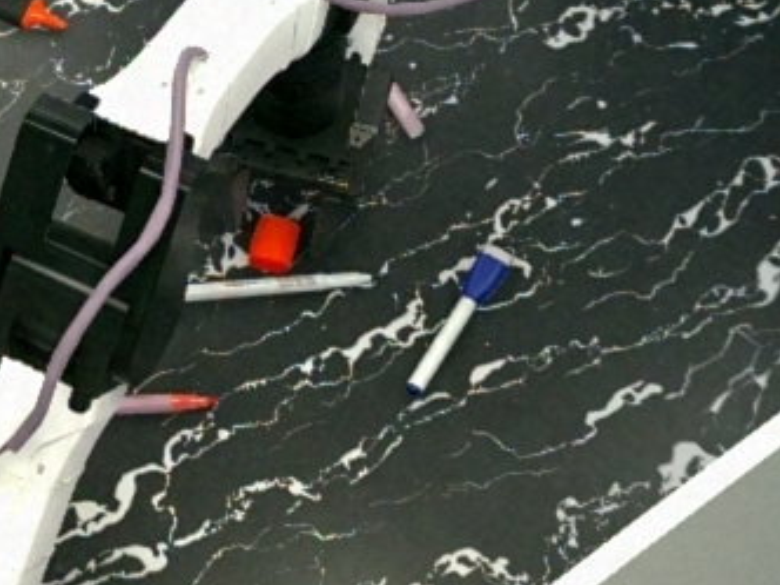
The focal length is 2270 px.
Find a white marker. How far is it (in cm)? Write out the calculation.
Position in the image: (426, 370)
Edges: (410, 394), (469, 300)
Apparent size = sqrt((469 - 410)^2 + (394 - 300)^2) = 111 px
Actual size: about 7.3 cm
Depth = focal length * actual size / apparent size = 2270 * 7.3 / 111 = 149.3 cm
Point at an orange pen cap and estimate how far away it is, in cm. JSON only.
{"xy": [278, 238], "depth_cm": 145.2}
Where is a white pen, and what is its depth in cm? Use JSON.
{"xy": [257, 290], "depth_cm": 144.4}
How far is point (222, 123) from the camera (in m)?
1.143
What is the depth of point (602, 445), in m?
1.387
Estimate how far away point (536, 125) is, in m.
1.494
